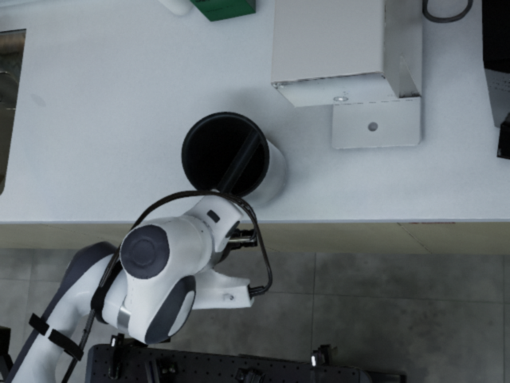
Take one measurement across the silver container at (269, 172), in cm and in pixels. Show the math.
True size ≈ 12.5 cm
Edge pixels: (256, 206), (279, 151)
Size in the image = sqrt((279 - 256)^2 + (206 - 151)^2) = 60 px
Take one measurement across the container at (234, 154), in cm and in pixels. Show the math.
True size ≈ 17.4 cm
Edge pixels: (182, 145), (269, 160)
Size in the image = sqrt((269 - 182)^2 + (160 - 145)^2) = 88 px
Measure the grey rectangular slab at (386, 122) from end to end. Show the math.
True size ≈ 17.2 cm
Edge pixels: (333, 125), (419, 121)
Size in the image = sqrt((419 - 333)^2 + (125 - 121)^2) = 86 px
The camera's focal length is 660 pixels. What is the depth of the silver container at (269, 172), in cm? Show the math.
Distance = focal length * true size / size in the image = 660 * 12.5 / 60 = 137.5 cm
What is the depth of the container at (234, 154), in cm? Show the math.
Distance = focal length * true size / size in the image = 660 * 17.4 / 88 = 130.5 cm
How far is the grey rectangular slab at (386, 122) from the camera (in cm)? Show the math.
Distance = focal length * true size / size in the image = 660 * 17.2 / 86 = 132.0 cm
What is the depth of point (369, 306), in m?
2.135
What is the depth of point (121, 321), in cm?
89.5
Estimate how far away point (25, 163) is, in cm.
167.7
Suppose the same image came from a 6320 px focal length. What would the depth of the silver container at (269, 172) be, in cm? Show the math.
Distance = focal length * true size / size in the image = 6320 * 12.5 / 60 = 1316.7 cm
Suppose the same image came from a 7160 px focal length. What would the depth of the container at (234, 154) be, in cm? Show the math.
Distance = focal length * true size / size in the image = 7160 * 17.4 / 88 = 1415.7 cm
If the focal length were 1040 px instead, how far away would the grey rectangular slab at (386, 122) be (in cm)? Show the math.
Distance = focal length * true size / size in the image = 1040 * 17.2 / 86 = 208.0 cm
